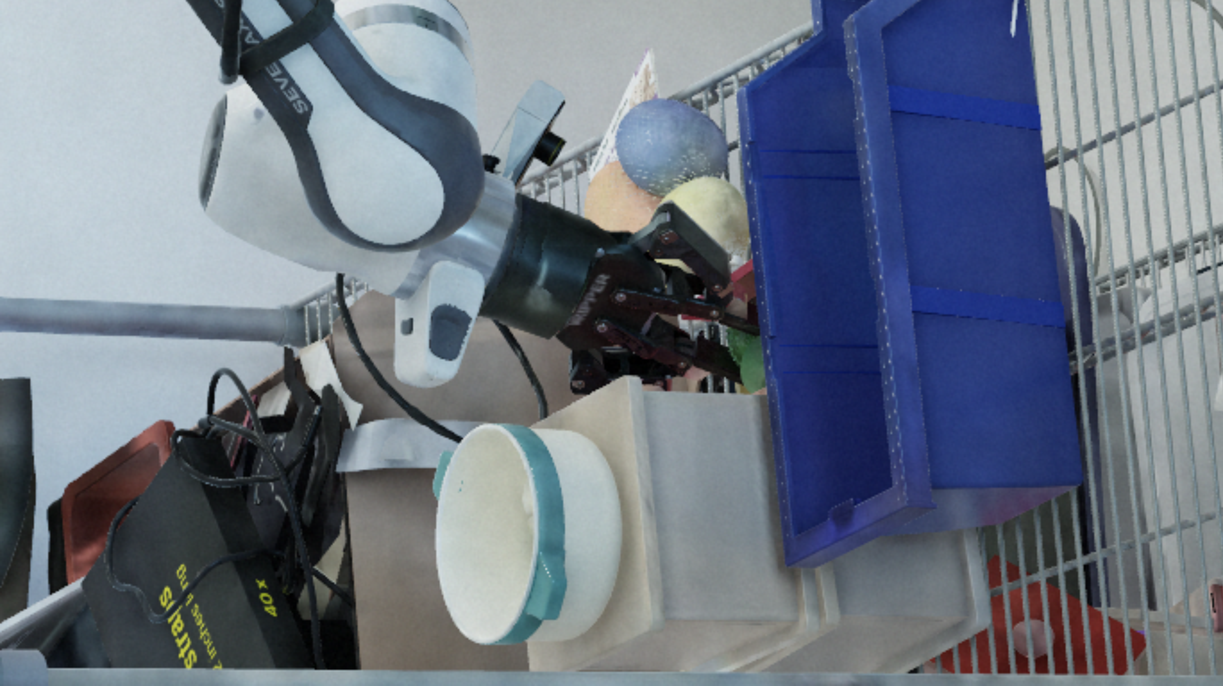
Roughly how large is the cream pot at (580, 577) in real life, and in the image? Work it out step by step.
Real span: about 12.2 cm
Edge pixels: (523, 425), (534, 641)
Span in pixels = sqrt((534 - 523)^2 + (641 - 425)^2) = 216 px
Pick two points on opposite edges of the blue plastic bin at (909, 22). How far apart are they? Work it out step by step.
Real span: about 17.5 cm
Edge pixels: (751, 251), (1051, 216)
Span in pixels = sqrt((1051 - 751)^2 + (251 - 216)^2) = 302 px
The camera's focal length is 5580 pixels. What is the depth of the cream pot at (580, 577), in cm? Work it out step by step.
Distance = focal length * real span / span in pixels = 5580 * 12.2 / 216 = 315.2 cm
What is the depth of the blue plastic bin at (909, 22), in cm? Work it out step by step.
Distance = focal length * real span / span in pixels = 5580 * 17.5 / 302 = 323.3 cm
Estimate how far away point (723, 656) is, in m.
3.255
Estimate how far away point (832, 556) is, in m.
3.155
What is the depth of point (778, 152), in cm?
325.1
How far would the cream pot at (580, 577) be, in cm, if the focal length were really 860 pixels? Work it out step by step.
Distance = focal length * real span / span in pixels = 860 * 12.2 / 216 = 48.6 cm
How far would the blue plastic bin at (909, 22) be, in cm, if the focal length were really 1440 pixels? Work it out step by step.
Distance = focal length * real span / span in pixels = 1440 * 17.5 / 302 = 83.4 cm
